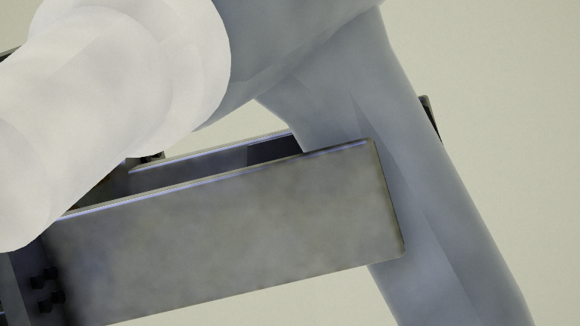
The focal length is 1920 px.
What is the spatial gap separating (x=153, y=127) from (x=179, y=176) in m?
0.135

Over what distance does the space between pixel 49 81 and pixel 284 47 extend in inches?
3.26

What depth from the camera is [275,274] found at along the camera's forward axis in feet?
1.550

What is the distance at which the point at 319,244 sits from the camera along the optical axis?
0.468 m

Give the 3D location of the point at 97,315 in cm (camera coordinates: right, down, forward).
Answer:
(-4.9, 3.9, 48.8)

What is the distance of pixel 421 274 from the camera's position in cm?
47.2

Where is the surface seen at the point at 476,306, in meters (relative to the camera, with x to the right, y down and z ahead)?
(0.046, 0.035, 0.474)

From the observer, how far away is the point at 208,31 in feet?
1.343

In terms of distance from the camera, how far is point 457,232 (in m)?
0.477

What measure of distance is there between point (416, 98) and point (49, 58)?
0.450 ft

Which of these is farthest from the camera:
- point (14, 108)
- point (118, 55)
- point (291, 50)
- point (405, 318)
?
point (405, 318)

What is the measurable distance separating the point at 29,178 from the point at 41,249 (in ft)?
0.424

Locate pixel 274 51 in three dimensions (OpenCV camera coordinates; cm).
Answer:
(-0.4, -2.5, 43.5)

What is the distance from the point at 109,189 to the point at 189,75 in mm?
160

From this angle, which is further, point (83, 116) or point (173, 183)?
point (173, 183)

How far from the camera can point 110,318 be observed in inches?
19.16

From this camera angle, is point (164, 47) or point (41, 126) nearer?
point (41, 126)

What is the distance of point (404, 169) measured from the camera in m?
0.474

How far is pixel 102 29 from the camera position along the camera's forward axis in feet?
1.291

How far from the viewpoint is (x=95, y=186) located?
53.8cm

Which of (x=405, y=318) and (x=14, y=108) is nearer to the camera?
(x=14, y=108)

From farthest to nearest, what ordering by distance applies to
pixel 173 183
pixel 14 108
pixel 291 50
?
pixel 173 183 → pixel 291 50 → pixel 14 108

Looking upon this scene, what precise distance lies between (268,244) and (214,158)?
0.067 metres
